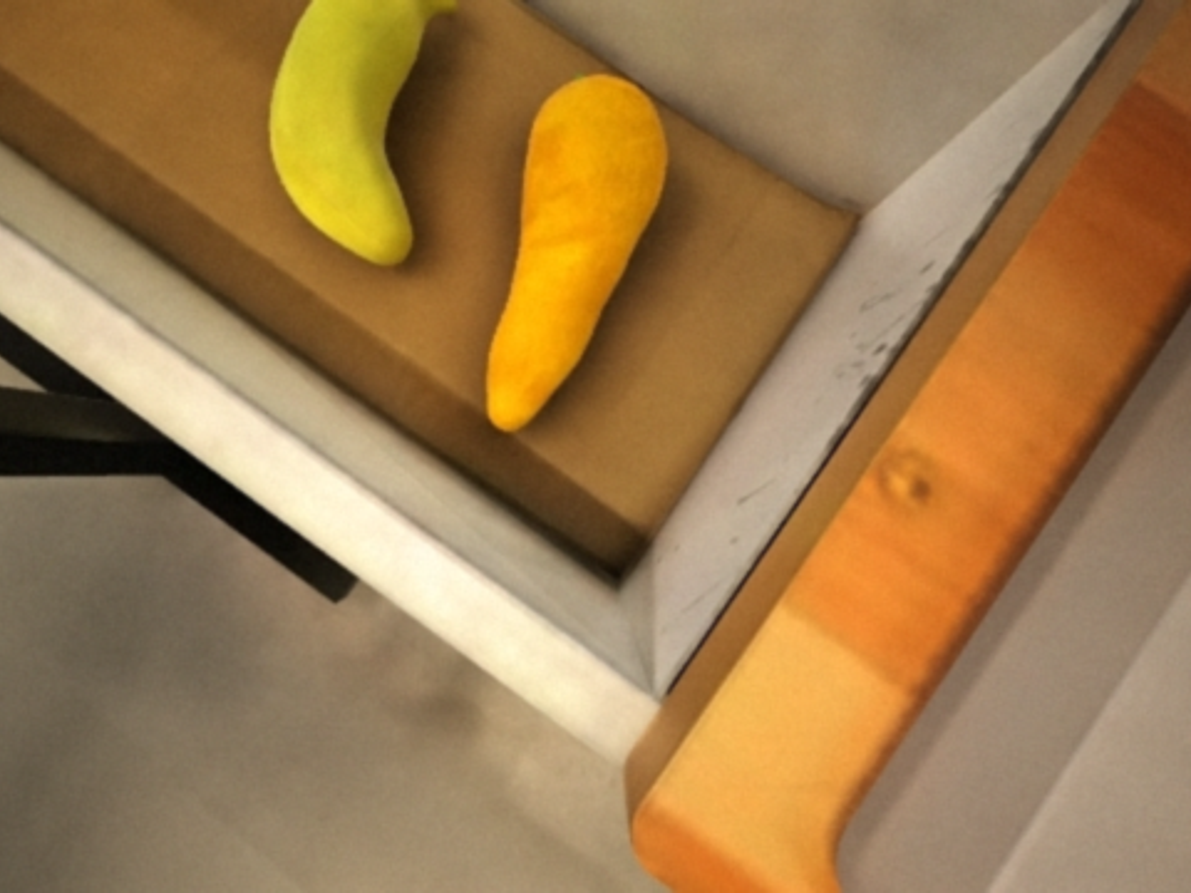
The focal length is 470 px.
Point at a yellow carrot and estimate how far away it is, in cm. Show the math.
Location: (554, 291)
Endpoints: (553, 393), (612, 76)
Span in pixels = sqrt((612 - 553)^2 + (393 - 76)^2) = 322 px
Real span: about 8.9 cm
Distance = focal length * real span / span in pixels = 470 * 8.9 / 322 = 13.0 cm
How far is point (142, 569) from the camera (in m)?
0.623
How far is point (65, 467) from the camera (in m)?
0.455
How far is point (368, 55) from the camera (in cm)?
12.9
